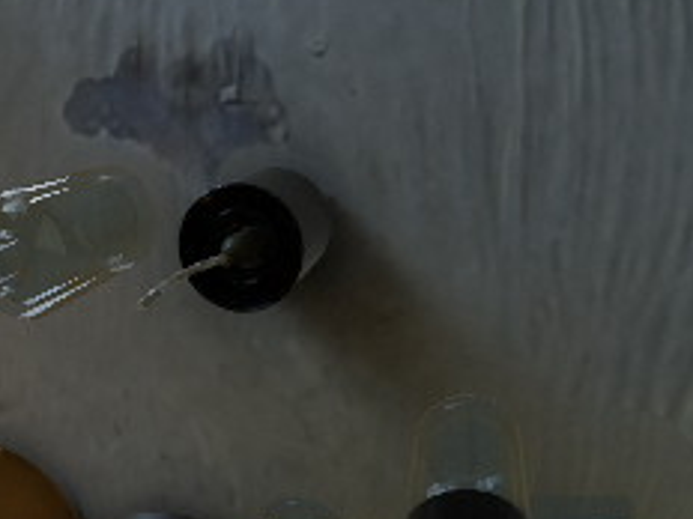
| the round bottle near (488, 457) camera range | 18.5 cm |
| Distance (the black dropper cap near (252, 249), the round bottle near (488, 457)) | 7.7 cm |
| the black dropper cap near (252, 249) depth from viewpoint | 18.6 cm |
